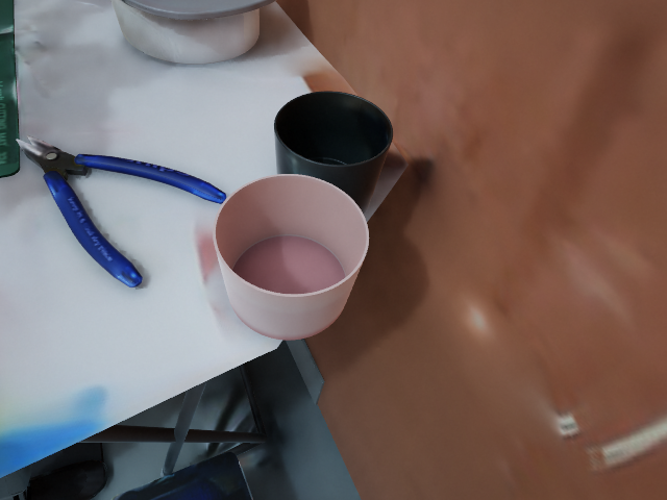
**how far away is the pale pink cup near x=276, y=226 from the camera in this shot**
Around 228 millimetres

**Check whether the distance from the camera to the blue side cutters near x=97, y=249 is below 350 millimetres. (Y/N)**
Y

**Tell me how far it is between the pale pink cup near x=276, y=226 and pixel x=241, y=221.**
Around 27 millimetres

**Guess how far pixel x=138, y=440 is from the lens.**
Around 471 millimetres

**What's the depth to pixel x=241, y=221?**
Around 206 millimetres

